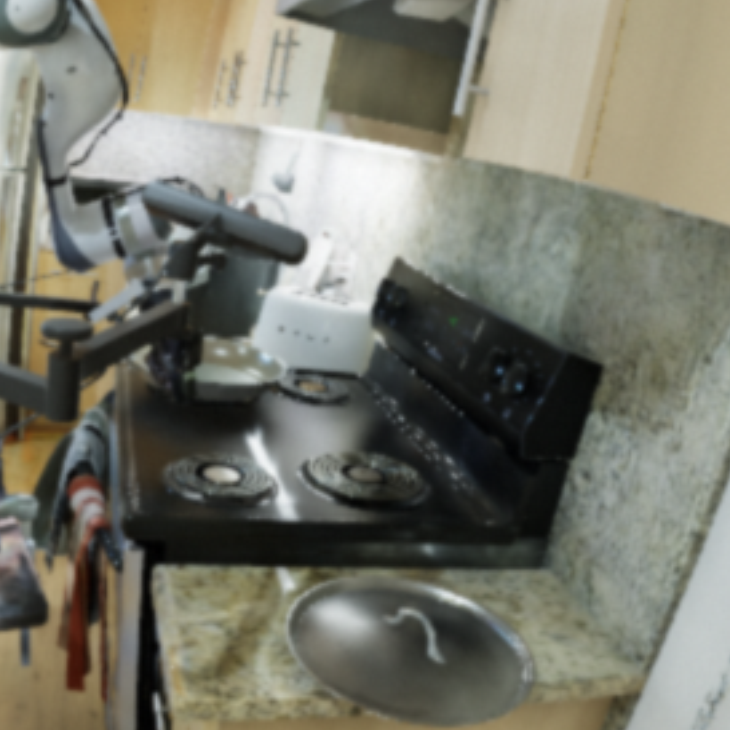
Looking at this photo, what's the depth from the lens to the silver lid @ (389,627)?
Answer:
969 millimetres
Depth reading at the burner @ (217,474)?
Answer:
1194 millimetres
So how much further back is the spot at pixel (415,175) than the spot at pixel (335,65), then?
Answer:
285 millimetres
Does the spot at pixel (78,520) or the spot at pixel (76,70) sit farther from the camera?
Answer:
the spot at pixel (78,520)
